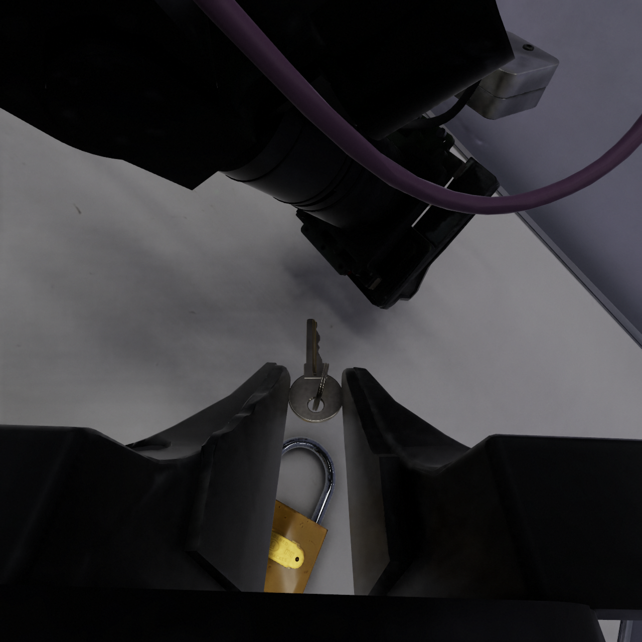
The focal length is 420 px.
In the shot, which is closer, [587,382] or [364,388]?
[364,388]

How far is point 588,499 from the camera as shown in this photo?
0.032 meters

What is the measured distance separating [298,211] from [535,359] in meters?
0.336

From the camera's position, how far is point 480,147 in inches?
22.20

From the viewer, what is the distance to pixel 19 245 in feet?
0.921

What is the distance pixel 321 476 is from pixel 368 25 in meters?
0.283

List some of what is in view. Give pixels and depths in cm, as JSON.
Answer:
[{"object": "small silver key", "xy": [310, 387], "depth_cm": 15.3}]

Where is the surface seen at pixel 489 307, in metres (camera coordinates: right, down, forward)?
(0.186, -0.015, 0.465)

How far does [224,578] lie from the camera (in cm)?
7.6

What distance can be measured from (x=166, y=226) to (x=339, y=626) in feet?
1.118

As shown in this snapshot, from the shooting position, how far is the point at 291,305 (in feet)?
1.169

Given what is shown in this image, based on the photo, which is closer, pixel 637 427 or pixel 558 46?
pixel 558 46

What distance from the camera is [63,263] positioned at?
289mm

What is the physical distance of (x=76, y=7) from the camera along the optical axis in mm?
97

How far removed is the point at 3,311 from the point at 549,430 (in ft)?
1.613

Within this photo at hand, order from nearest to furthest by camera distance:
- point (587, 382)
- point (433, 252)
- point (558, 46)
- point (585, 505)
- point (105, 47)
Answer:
point (585, 505) < point (105, 47) < point (433, 252) < point (558, 46) < point (587, 382)

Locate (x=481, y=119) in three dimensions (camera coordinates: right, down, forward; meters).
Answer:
(0.206, -0.258, 0.539)

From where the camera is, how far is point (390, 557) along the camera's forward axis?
6.3 centimetres
